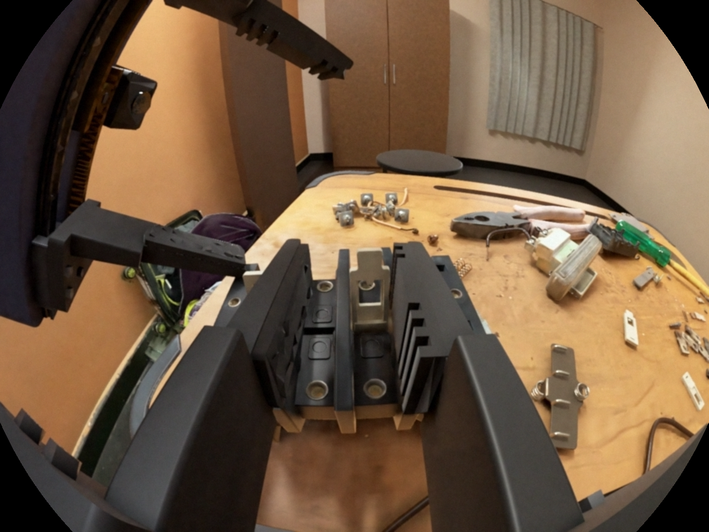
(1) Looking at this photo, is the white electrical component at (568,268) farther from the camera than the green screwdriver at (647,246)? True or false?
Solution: false
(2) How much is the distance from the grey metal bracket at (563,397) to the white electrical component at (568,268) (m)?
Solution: 0.091 m
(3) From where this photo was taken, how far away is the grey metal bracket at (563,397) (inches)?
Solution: 3.5 in
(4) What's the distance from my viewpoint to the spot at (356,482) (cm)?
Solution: 8.0 cm
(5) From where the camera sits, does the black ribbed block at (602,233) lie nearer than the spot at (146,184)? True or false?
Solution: true
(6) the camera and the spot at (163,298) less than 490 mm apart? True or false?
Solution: false
